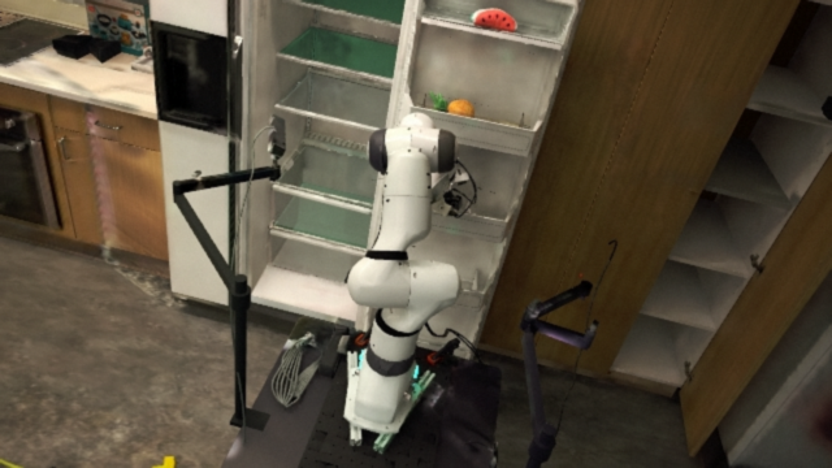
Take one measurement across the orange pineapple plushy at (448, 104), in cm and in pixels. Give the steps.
Actual size ≈ 13.3 cm
Endpoints: (433, 100), (474, 111)
Apparent size = √((474 − 433)² + (111 − 100)²) = 42 px
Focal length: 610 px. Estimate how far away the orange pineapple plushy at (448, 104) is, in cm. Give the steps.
Depth = focal length × actual size ÷ apparent size = 610 × 13.3 ÷ 42 = 193.2 cm
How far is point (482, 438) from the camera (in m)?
1.521
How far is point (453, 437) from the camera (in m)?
1.511
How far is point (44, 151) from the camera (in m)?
2.596
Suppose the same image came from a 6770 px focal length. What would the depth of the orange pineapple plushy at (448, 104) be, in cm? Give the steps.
Depth = focal length × actual size ÷ apparent size = 6770 × 13.3 ÷ 42 = 2143.8 cm
